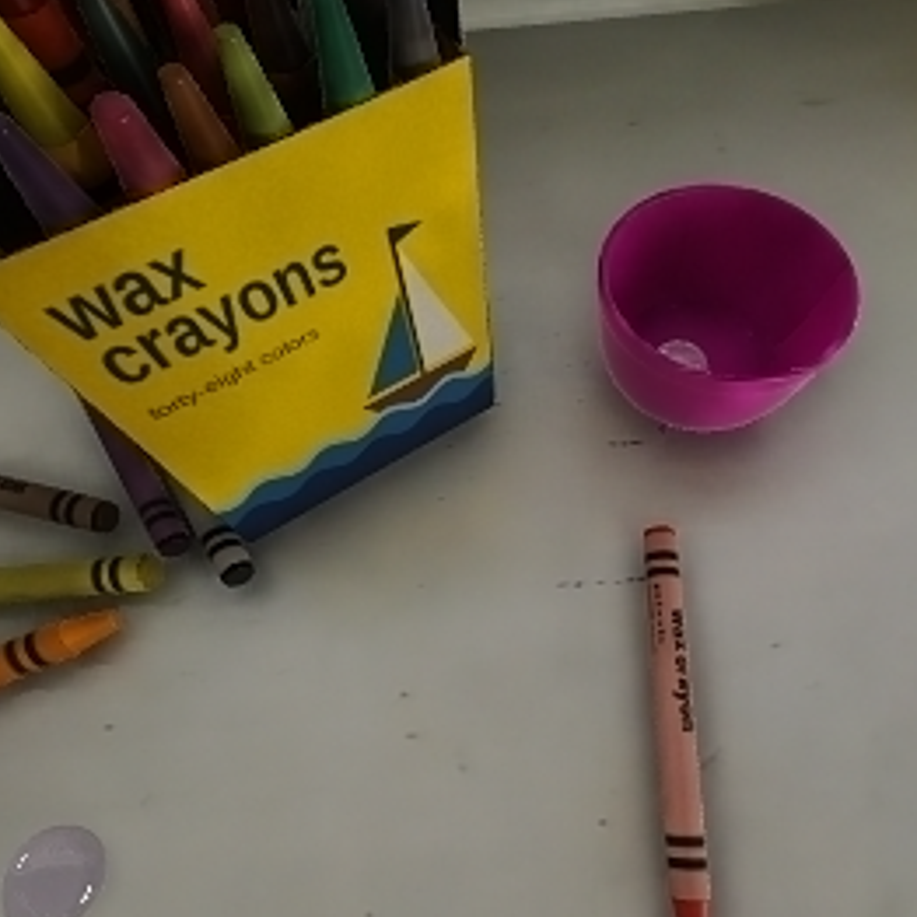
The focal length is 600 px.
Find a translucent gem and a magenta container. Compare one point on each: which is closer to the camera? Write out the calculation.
Translucent gem: at (50, 873), depth ≈ 11.6 cm
Magenta container: at (733, 243), depth ≈ 15.7 cm
Comparison: 11.6 < 15.7
Answer: translucent gem
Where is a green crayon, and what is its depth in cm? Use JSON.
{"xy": [337, 64], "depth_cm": 7.7}
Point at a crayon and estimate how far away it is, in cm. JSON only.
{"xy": [666, 684], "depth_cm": 13.1}
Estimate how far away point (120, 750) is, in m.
0.13
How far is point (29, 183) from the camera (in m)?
0.07
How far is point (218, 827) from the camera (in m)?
0.13
